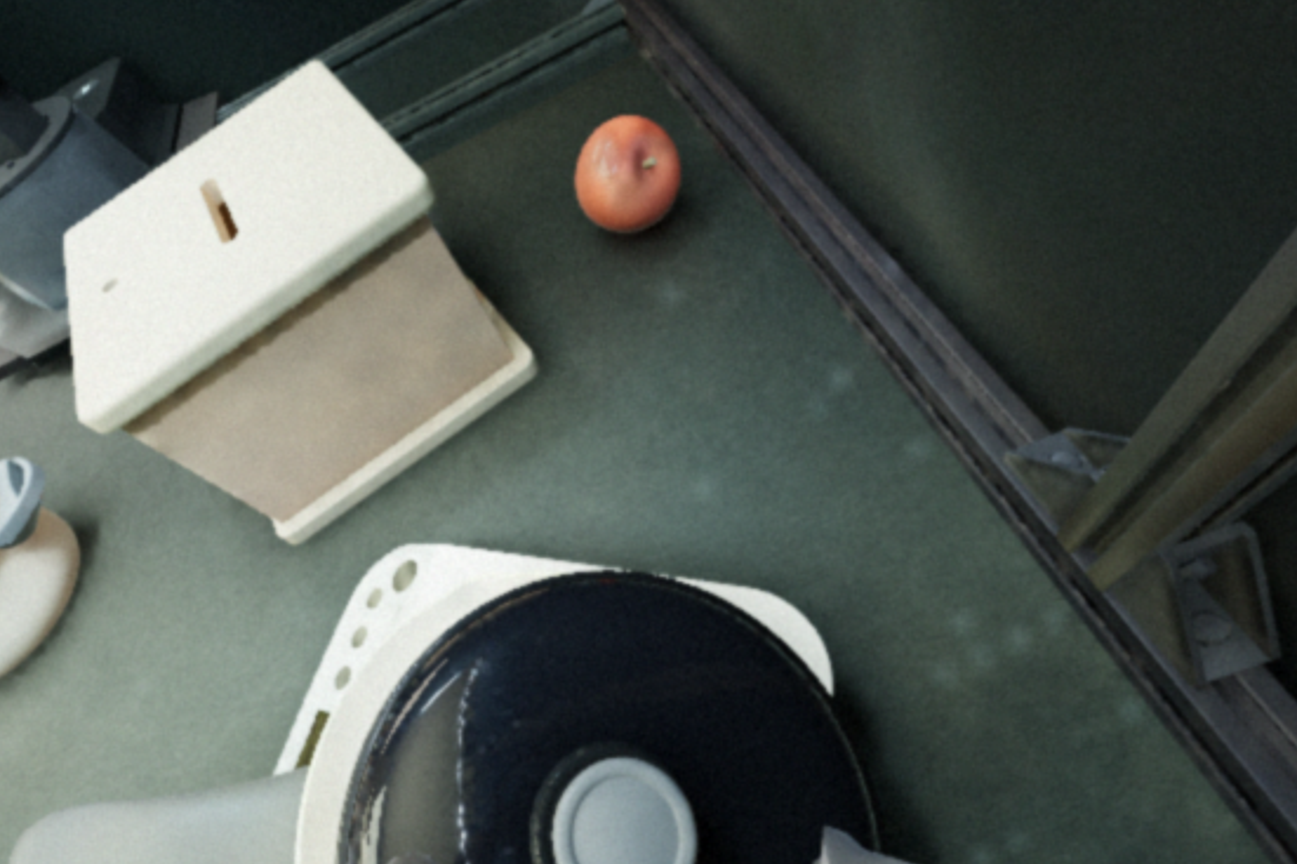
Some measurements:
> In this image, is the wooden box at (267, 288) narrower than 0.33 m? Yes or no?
Yes.
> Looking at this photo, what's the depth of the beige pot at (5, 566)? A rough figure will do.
Around 0.30 m.
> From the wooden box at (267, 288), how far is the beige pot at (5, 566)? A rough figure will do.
Around 0.22 m.
